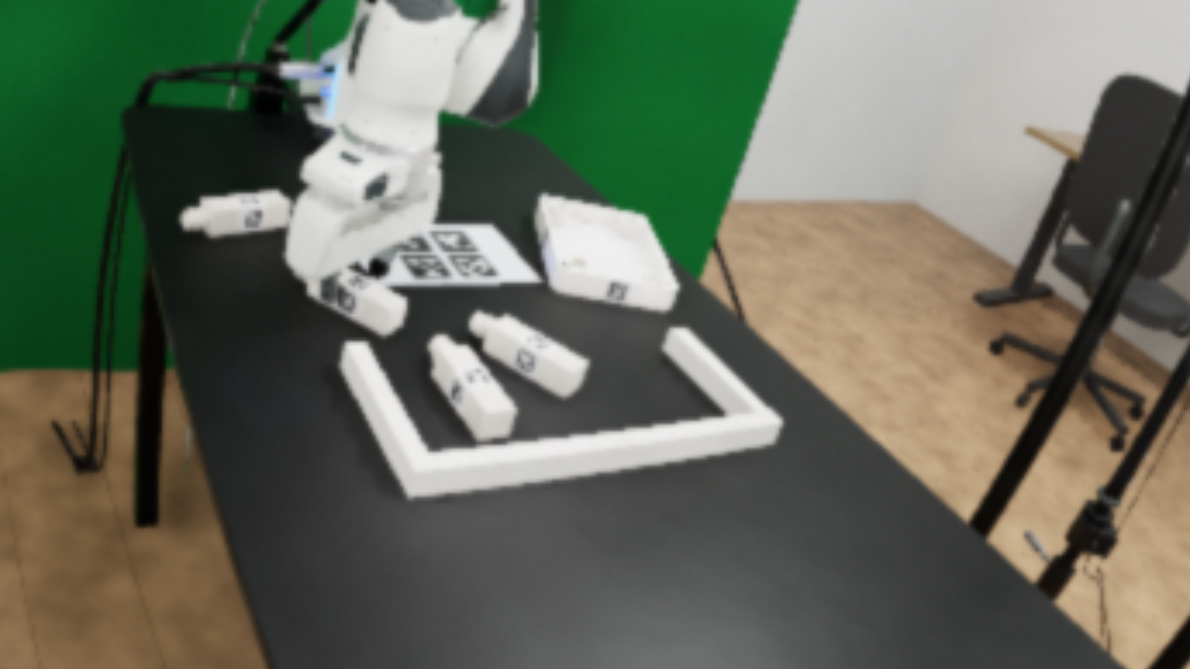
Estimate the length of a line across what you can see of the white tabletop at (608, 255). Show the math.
True span ≈ 16.6 cm
Edge pixels: (538, 241), (668, 267)
Apparent span = √((668 - 538)² + (267 - 241)²) = 133 px
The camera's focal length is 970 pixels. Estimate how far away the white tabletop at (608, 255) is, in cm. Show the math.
Depth = focal length · true span / apparent span = 970 · 16.6 / 133 = 121.1 cm
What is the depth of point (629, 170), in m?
2.335
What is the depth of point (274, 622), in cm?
57.5
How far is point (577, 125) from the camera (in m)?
2.194
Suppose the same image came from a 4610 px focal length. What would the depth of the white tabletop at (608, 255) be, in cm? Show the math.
Depth = focal length · true span / apparent span = 4610 · 16.6 / 133 = 575.4 cm
